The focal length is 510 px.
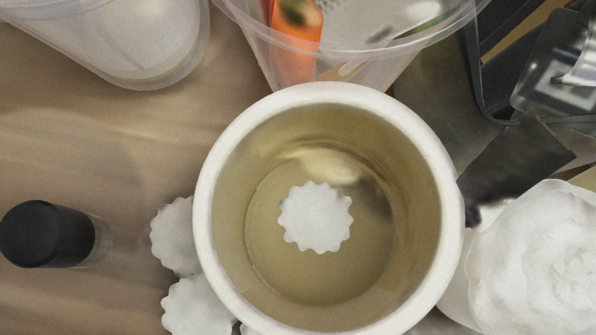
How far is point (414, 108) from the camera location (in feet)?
0.637

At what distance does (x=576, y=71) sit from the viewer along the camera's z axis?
124 mm

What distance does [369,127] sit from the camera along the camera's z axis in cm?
16.6

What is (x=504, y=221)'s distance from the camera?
14.8 cm

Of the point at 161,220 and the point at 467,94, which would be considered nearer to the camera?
the point at 467,94

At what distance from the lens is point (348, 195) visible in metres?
0.215

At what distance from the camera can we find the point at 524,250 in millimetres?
142

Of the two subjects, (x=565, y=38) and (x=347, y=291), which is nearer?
(x=565, y=38)

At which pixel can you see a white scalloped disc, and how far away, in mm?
(326,212), 212 mm

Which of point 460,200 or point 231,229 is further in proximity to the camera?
point 231,229

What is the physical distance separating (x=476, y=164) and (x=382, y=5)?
0.051 metres

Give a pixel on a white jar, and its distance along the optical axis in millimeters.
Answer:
(400, 191), 189 millimeters

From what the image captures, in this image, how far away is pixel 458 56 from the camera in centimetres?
13.9

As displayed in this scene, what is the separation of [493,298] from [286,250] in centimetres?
8.9

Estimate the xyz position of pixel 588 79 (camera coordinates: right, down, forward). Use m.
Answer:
(0.071, -0.022, 0.126)

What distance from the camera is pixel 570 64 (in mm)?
133

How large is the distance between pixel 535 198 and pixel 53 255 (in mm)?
153

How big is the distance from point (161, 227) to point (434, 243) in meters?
0.116

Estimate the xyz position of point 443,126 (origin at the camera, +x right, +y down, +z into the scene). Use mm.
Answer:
(46, -13, 162)
